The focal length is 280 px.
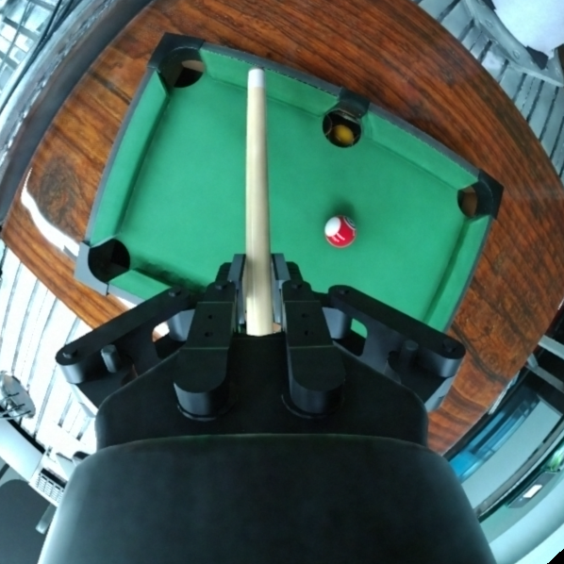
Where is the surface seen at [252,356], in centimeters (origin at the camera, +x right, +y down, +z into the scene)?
(-0.8, 2.1, 7.8)

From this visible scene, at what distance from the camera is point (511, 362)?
365 millimetres

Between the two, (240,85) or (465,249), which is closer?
(240,85)

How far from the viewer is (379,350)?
9.4 cm

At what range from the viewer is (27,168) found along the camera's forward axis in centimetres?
23.9

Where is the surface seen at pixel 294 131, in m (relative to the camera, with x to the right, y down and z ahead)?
(0.011, -0.121, 0.207)

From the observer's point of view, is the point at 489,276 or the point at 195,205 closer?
the point at 195,205

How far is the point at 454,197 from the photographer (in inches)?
9.04

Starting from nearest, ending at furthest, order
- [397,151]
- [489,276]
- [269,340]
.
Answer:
[269,340]
[397,151]
[489,276]

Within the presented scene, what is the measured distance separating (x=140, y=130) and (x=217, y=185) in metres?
0.080

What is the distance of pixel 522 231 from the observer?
12.09 inches

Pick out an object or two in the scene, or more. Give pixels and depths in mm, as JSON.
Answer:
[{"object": "keyboard", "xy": [55, 489], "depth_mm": 383}, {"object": "red pool ball", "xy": [339, 228], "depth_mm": 206}]

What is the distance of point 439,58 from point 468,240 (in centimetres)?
24.4

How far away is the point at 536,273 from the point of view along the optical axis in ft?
1.075

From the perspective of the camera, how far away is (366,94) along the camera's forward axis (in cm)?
25.3

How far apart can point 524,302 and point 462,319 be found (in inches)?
5.62

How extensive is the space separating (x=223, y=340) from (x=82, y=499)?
0.055 metres

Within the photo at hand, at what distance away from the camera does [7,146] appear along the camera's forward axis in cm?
18.6
